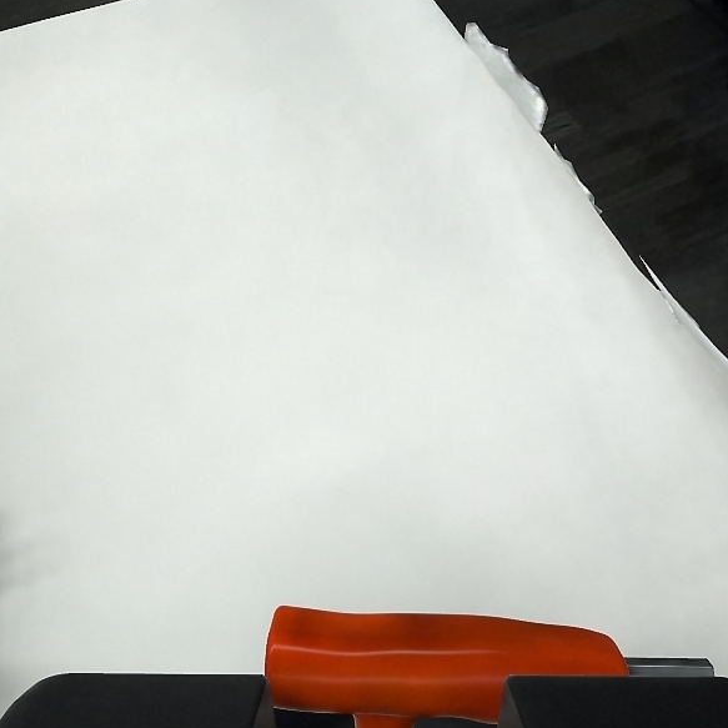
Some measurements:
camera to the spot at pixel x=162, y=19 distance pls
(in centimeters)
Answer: The depth is 50.5 centimeters.
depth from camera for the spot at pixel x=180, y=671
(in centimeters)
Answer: Maybe 29.1 centimeters.
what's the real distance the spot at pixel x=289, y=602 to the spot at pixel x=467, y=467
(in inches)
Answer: roughly 4.8 inches
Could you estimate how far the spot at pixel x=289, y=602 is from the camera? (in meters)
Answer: I'd say 0.301 meters.
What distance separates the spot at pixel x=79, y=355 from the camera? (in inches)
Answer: Depth: 14.8 inches.
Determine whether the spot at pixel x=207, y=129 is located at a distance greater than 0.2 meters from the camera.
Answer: yep
